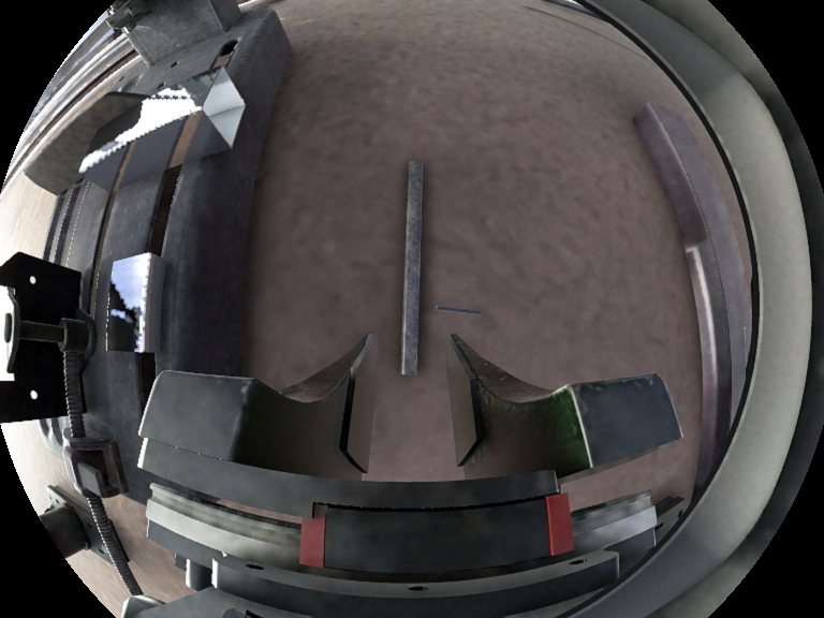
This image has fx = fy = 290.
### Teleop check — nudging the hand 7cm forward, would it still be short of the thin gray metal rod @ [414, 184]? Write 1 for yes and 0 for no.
1

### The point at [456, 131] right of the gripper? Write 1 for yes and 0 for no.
1

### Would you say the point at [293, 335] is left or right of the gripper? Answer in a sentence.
From the hand's current position, the point at [293, 335] is to the left.

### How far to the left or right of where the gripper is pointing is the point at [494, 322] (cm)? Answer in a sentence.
In the left-right direction, the point at [494, 322] is displaced from the claw by 5.6cm right.

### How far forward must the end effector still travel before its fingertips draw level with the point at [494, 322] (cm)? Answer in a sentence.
The point at [494, 322] lies ahead of the gripper tips, along the gripper axis, by 3.2cm.

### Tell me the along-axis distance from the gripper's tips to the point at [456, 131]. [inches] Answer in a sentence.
The fingertips would draw level with the point at [456, 131] after a forward move of 6.6in.

